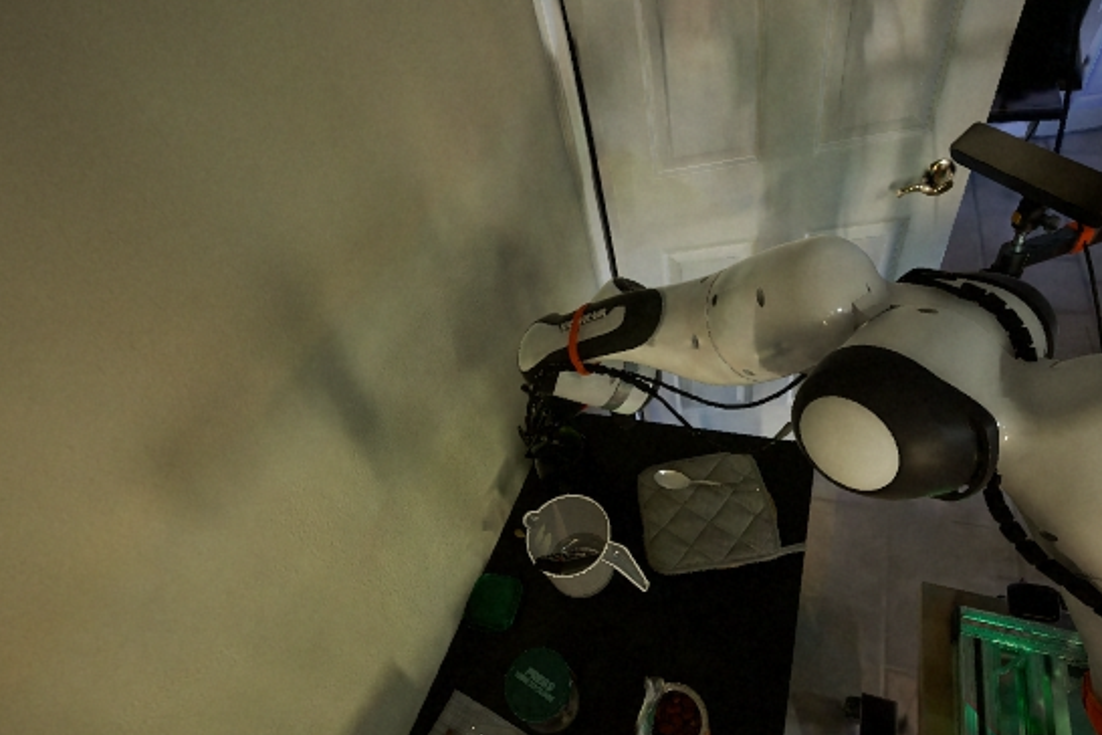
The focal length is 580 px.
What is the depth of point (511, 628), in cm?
91.2
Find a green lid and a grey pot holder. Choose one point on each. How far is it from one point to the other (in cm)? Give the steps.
Green lid: at (549, 679), depth ≈ 74.0 cm
Grey pot holder: at (675, 542), depth ≈ 93.1 cm
Gap across the image ≈ 22.9 cm
Depth gap = 93.1 − 74.0 = 19.1 cm
Total distance = √(gap across the image² + depth gap²) = √(22.9² + 19.1²) = 29.8 cm
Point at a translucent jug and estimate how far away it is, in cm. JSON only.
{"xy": [584, 513], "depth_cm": 92.9}
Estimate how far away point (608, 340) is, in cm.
57.0
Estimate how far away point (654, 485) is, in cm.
101.1
